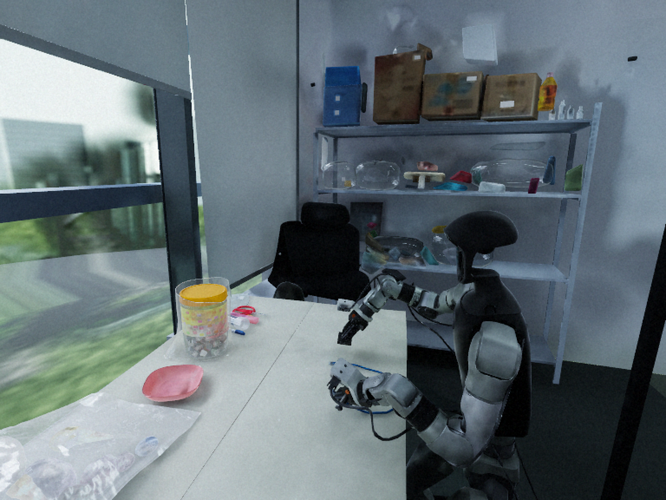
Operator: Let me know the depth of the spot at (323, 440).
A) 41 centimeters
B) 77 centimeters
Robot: B
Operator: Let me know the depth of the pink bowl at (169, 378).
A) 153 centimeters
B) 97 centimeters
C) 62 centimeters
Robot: B
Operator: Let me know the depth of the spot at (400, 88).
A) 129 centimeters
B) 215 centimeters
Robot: B
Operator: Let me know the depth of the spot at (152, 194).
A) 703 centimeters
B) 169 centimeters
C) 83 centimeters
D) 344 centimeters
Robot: B
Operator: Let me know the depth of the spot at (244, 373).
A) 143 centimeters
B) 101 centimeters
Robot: B
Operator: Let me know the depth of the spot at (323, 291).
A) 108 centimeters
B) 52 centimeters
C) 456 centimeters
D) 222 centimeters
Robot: D
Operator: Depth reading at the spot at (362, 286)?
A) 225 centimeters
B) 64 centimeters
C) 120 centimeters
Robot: A
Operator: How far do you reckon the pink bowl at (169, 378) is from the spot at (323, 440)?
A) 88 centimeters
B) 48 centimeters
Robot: B
